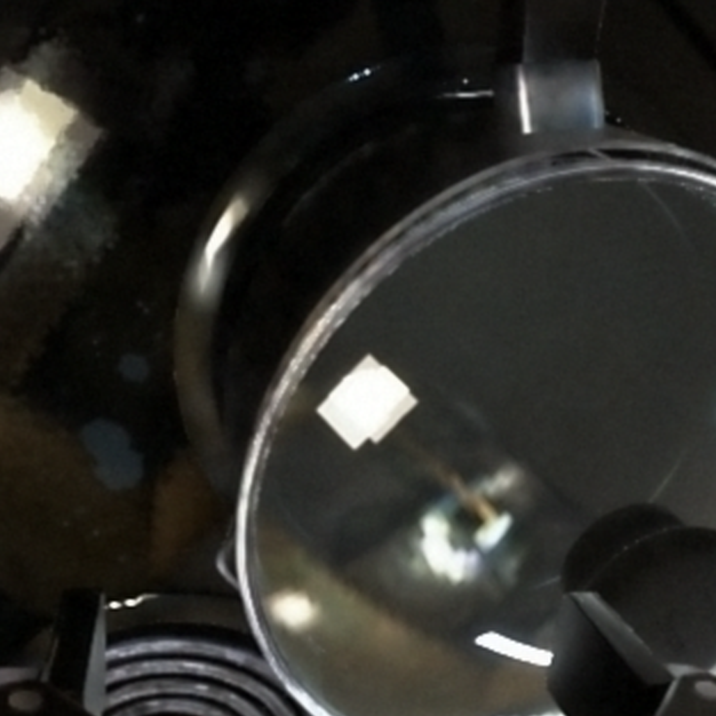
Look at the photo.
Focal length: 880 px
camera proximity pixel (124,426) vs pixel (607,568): Pixel (607,568)
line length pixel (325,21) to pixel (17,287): 0.144 metres
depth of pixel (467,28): 0.294 metres
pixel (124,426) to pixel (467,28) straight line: 0.195 metres
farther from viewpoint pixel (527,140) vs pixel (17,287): Pixel (17,287)
